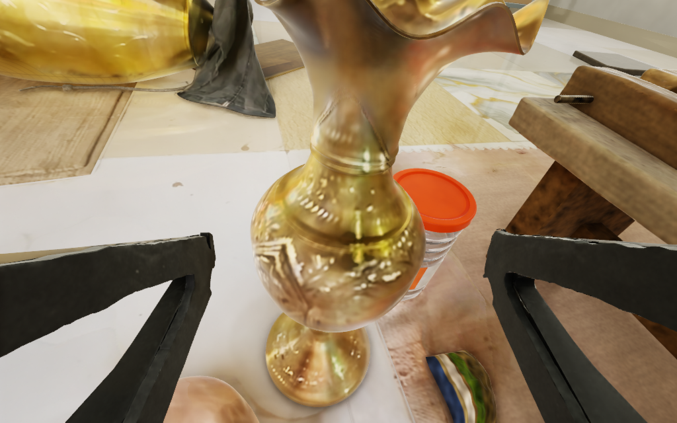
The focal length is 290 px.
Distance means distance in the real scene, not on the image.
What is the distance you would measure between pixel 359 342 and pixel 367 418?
6.8 centimetres

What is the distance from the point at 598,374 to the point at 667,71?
0.488 meters

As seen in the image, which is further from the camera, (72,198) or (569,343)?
(72,198)

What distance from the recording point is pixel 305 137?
670 mm

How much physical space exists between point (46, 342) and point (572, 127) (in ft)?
1.899

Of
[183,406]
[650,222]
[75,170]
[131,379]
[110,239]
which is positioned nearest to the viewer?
[131,379]

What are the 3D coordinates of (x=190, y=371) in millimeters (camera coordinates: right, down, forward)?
(-151, 163, 299)

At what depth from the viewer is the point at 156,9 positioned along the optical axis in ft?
1.961

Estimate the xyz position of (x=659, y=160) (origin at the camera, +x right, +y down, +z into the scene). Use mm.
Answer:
(286, -45, 261)

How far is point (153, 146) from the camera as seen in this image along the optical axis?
0.576m

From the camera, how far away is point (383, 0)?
0.148 m

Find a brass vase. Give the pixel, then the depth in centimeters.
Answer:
(315, 247), 15.2 centimeters

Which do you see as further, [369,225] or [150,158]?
[150,158]

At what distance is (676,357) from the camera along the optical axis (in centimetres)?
29.4

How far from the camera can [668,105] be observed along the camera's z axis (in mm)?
256

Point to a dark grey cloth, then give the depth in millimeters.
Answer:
[237, 83], 753 millimeters

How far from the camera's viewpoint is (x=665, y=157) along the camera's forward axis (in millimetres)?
260

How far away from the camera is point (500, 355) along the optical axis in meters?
0.346

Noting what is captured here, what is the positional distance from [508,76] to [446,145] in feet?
2.657
